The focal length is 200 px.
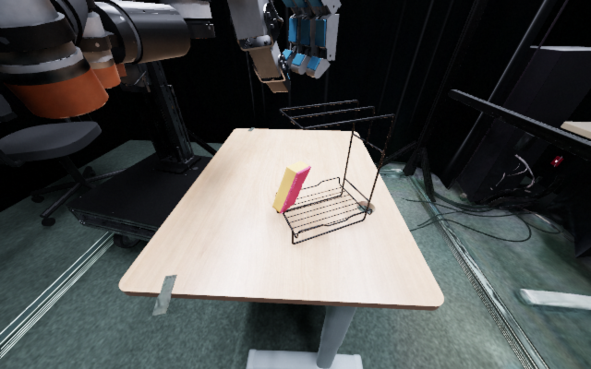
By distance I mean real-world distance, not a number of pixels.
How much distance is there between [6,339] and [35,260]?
0.479m

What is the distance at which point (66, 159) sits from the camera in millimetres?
1373

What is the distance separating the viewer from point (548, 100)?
3.632ft

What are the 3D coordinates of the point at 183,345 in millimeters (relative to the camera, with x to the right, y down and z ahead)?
(-454, 652, 825)

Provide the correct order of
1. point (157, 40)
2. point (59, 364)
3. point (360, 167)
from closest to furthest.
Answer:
point (157, 40), point (360, 167), point (59, 364)

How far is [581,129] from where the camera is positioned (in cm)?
74.1

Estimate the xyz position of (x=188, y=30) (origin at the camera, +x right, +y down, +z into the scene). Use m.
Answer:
(-0.267, -0.384, 0.509)

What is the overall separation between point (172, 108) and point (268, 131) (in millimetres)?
526

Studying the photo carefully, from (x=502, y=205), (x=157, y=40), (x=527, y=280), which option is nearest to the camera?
(x=157, y=40)

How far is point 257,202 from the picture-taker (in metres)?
0.564

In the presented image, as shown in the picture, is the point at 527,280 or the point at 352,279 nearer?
the point at 352,279

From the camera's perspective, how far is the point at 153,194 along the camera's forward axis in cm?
98.3

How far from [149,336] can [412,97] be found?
2.195m

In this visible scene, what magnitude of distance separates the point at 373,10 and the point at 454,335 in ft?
6.099

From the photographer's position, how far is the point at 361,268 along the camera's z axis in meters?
0.407

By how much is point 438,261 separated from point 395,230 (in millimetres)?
913

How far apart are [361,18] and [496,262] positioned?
1.719 m

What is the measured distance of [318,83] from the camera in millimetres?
1749

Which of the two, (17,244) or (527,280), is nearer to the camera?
(527,280)

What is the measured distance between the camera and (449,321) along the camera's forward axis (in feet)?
2.960

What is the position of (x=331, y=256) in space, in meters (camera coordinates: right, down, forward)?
(0.075, 0.152, 0.428)

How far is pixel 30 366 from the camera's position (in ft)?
2.521
